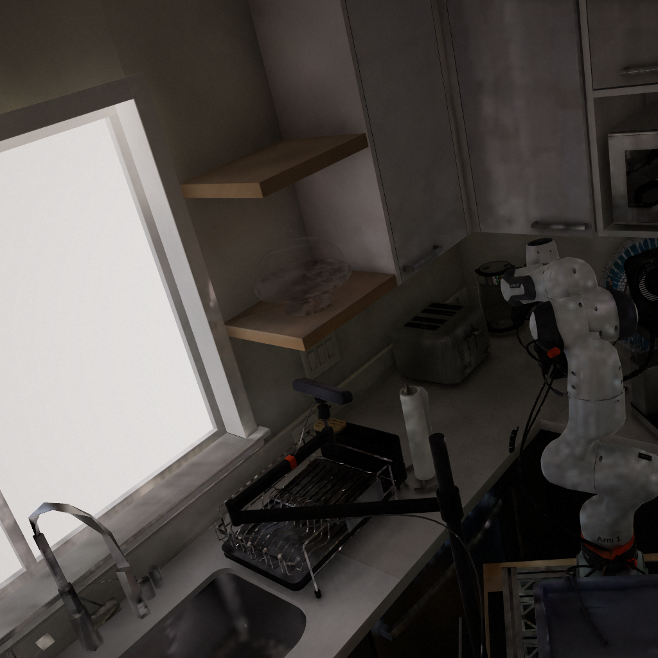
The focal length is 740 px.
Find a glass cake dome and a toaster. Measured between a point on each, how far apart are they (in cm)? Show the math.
Glass cake dome: pixel (292, 269), depth: about 195.1 cm
Toaster: pixel (446, 340), depth: about 248.8 cm
Difference across the image: about 53.0 cm
Depth difference = 248.8 - 195.1 = 53.7 cm
Total distance = sqrt(difference across the image^2 + depth difference^2) = sqrt(53.0^2 + 53.7^2) = 75.4 cm
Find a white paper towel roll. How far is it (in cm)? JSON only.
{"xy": [422, 470], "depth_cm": 210.4}
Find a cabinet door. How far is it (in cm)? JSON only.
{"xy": [389, 26], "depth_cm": 202.3}
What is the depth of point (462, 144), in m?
2.332
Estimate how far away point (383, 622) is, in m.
1.813
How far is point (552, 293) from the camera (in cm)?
163.7
